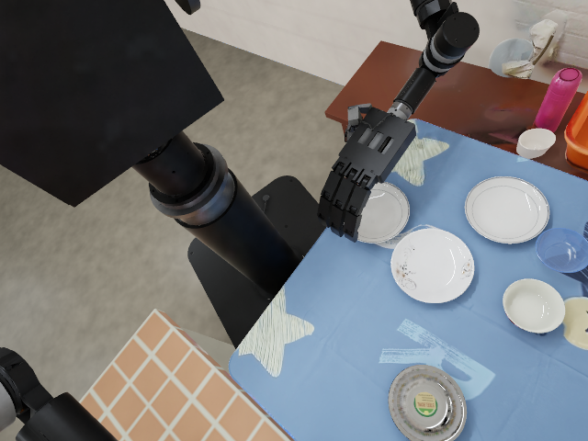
How far does the white plate located at column 423, row 271 lie from the point of view of this shot?
Answer:
33.9 in
Depth estimate for the clear blue plastic bowl located at column 564, row 248, please.
Answer:
31.6 in
For the log: distance between the white cup located at column 545, row 140 and the clear blue plastic bowl located at column 564, row 248?
Answer:
17.3 in
Relative to the camera, is pixel column 562, row 309 nearer than the white cup located at column 545, row 140? True or false?
Answer:
true
